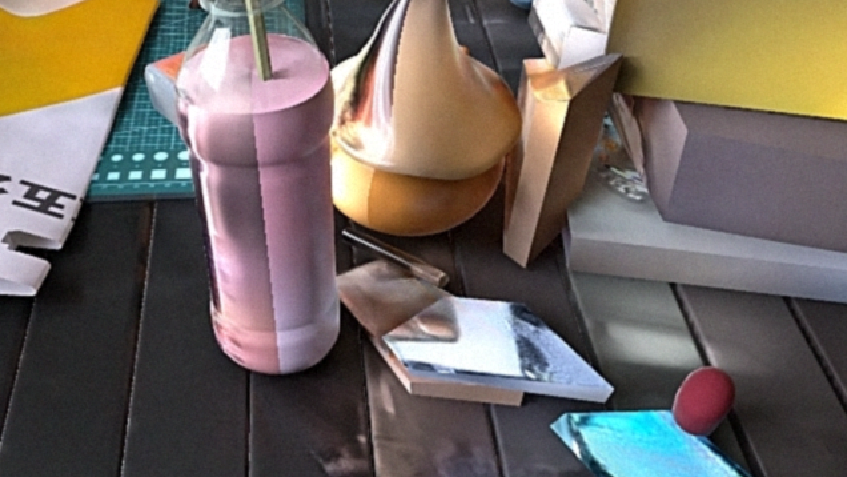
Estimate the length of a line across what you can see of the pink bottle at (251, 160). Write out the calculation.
Real size ≈ 5.7 cm
Edges: (190, 171), (330, 148)
Size in the image = √((330 − 190)² + (171 − 148)²) = 142 px
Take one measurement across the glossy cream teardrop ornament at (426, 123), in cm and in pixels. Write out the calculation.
Real size ≈ 8.5 cm
Edges: (374, 32), (458, 178)
Size in the image = √((458 − 374)² + (178 − 32)²) = 168 px
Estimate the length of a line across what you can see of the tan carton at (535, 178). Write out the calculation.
Real size ≈ 11.0 cm
Edges: (511, 258), (571, 65)
Size in the image = √((571 − 511)² + (258 − 65)²) = 202 px
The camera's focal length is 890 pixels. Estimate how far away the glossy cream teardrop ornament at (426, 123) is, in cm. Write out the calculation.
Depth = focal length × real size / size in the image = 890 × 8.5 / 168 = 45.0 cm
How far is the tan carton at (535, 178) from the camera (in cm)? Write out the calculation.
Depth = focal length × real size / size in the image = 890 × 11.0 / 202 = 48.5 cm
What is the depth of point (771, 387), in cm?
44.1
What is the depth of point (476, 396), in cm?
43.2
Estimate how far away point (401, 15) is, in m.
0.438
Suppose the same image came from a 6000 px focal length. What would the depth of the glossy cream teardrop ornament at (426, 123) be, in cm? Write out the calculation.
Depth = focal length × real size / size in the image = 6000 × 8.5 / 168 = 303.6 cm
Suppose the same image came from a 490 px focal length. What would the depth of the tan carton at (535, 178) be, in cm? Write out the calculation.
Depth = focal length × real size / size in the image = 490 × 11.0 / 202 = 26.7 cm
